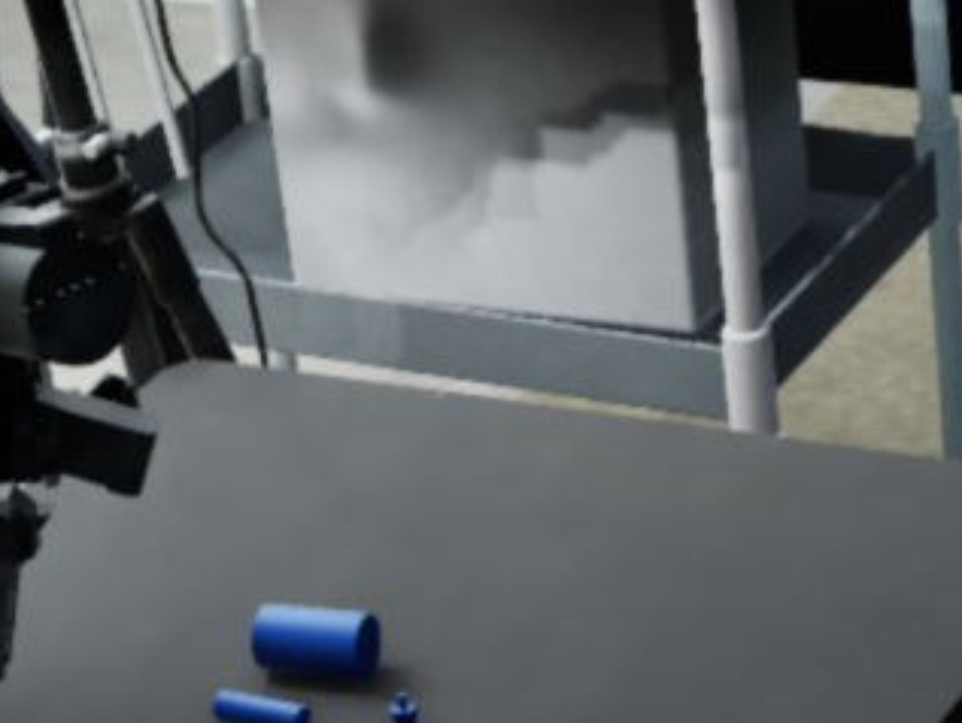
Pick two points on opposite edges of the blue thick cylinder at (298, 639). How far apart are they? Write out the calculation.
Actual size: about 6.5 cm
Opposite edges: (251, 635), (378, 647)
Apparent size = sqrt((378 - 251)^2 + (647 - 635)^2) = 128 px
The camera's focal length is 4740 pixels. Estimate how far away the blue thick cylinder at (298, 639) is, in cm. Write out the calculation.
Distance from the camera = focal length * actual size / apparent size = 4740 * 6.5 / 128 = 240.7 cm
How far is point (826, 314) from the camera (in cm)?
378.6
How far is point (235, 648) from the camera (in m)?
2.461
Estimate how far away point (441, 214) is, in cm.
382.8
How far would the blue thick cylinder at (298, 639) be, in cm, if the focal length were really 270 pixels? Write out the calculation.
Distance from the camera = focal length * actual size / apparent size = 270 * 6.5 / 128 = 13.7 cm
